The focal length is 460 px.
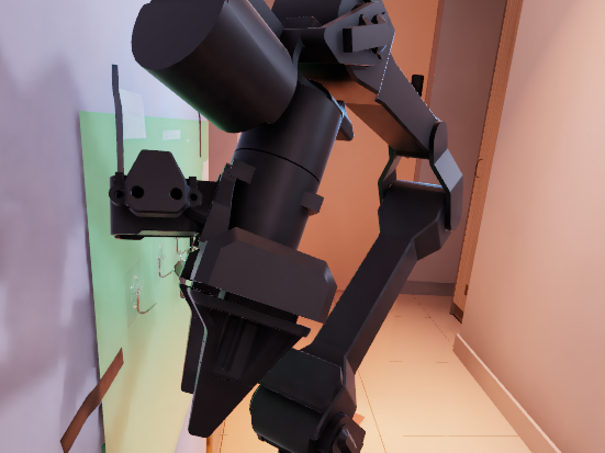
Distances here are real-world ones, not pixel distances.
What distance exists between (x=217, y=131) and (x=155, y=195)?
1862mm

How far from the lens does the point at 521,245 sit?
191.0cm

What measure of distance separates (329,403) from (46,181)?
24.8 centimetres

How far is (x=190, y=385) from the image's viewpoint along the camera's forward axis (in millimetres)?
312

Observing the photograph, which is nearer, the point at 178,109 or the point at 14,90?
the point at 14,90

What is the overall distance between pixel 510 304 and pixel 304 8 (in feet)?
6.38

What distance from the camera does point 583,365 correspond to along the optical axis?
144.7 cm

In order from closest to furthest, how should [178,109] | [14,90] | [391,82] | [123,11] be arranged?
[14,90] → [391,82] → [123,11] → [178,109]

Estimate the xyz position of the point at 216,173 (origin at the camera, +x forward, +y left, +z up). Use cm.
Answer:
(207.4, 36.5, 21.8)

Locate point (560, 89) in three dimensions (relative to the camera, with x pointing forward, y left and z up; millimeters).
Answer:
(1752, -975, 507)

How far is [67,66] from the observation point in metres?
0.32

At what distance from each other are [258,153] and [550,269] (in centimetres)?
172.3

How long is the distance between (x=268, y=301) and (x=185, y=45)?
11.7cm

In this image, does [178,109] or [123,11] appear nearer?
[123,11]

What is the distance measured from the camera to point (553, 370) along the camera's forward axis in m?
1.60

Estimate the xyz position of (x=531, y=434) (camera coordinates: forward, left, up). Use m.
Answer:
(1.659, -0.890, -0.807)

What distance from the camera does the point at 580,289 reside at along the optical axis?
1.51 metres

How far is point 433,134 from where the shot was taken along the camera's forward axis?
1.453ft

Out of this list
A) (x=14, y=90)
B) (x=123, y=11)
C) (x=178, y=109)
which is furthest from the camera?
(x=178, y=109)

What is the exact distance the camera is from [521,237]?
1917mm

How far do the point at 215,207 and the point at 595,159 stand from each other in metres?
1.63

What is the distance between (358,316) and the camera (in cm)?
41.5
